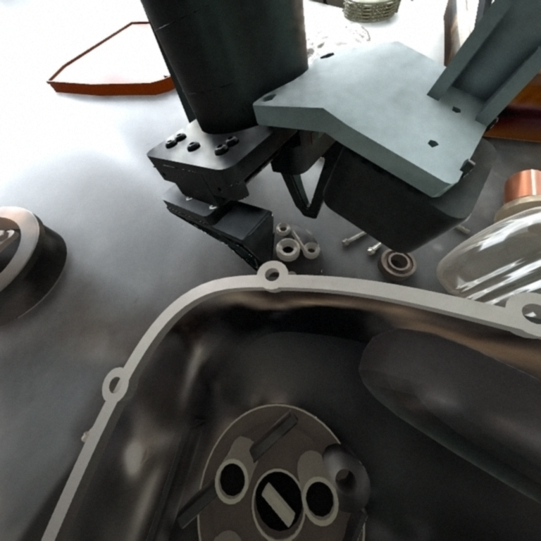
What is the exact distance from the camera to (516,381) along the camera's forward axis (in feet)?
0.28

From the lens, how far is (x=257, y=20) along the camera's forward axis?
0.213ft

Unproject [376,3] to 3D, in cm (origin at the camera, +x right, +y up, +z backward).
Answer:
(21.0, 52.8, -40.8)

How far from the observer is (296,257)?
0.612 feet

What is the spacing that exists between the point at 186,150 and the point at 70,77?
1.819ft

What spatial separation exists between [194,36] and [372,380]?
158mm

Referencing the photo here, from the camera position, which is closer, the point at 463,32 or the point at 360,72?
the point at 360,72

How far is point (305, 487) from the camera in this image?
0.09m

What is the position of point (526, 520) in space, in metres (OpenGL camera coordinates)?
(0.138, -0.135, -0.111)

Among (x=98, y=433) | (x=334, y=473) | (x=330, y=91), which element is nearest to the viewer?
(x=330, y=91)

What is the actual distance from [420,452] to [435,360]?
8.2 centimetres

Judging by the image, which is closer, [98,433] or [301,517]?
[98,433]

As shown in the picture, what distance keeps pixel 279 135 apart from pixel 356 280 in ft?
0.21

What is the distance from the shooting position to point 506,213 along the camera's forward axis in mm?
180

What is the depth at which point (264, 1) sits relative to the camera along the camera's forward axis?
6.3 centimetres

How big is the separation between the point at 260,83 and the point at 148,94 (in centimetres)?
43.2

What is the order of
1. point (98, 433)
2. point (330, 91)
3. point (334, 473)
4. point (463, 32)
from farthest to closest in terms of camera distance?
point (463, 32) > point (334, 473) > point (98, 433) > point (330, 91)

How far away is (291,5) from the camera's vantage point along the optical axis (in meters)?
0.07

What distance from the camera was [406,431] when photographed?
0.430 feet

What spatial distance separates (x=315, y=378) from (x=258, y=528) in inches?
3.21

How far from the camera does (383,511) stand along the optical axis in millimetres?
116

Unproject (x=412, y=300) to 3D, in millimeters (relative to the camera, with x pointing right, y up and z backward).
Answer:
(52, -11, -76)

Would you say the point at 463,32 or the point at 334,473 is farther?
the point at 463,32
